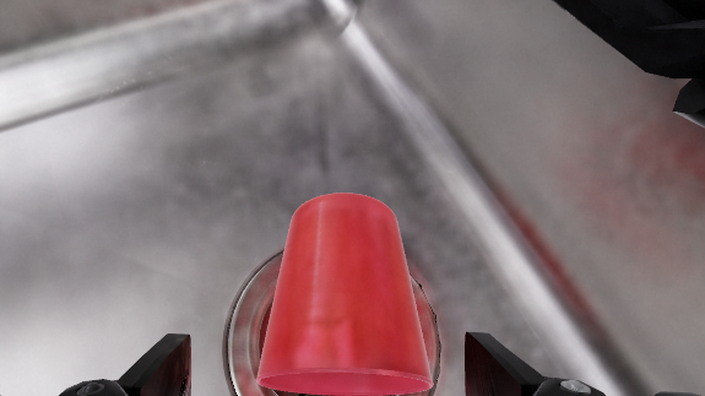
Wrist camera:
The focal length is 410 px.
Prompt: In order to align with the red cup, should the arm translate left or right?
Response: right

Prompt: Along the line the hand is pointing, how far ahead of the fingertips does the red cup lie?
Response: around 2.4 centimeters

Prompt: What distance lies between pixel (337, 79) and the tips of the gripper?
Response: around 22.6 centimeters

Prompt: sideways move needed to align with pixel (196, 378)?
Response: 6.8 centimeters left

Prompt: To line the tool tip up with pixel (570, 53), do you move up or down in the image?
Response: up

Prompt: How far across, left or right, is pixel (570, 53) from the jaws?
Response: 10.0 centimeters right

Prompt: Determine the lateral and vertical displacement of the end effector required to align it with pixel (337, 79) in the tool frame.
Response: 0.9 centimeters right; 14.3 centimeters up

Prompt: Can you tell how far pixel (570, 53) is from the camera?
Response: around 17.0 centimeters

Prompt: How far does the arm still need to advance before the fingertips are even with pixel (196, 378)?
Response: around 7.2 centimeters

